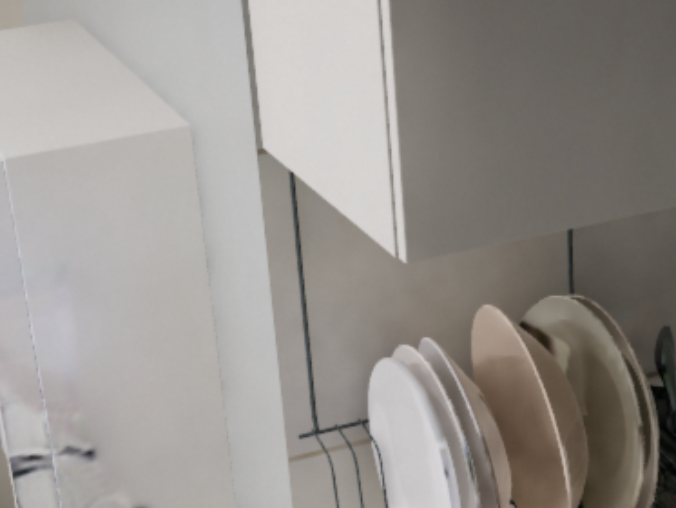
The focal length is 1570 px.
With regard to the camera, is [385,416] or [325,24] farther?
[385,416]

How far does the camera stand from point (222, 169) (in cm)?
165.2

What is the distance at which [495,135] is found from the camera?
1178mm

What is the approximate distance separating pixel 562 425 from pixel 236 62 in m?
0.462

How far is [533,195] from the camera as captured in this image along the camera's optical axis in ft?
3.957

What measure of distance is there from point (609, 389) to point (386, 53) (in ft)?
1.676

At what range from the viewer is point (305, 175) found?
1379 mm

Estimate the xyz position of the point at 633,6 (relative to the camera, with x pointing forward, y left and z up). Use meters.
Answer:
(1.184, -0.221, 0.185)

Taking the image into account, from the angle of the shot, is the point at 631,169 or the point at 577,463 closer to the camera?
the point at 631,169

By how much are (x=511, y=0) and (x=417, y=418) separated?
46.7 cm

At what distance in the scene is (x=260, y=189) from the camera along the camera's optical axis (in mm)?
1523

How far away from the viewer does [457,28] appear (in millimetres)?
1139

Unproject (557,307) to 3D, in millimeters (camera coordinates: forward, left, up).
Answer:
(1541, -214, -52)

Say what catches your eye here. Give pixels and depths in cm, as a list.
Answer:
- white plate [430, 474]: 146.8 cm

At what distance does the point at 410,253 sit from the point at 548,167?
125 millimetres

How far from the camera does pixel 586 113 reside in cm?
120.0

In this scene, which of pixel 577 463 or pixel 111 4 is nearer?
pixel 577 463

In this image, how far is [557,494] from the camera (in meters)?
1.529
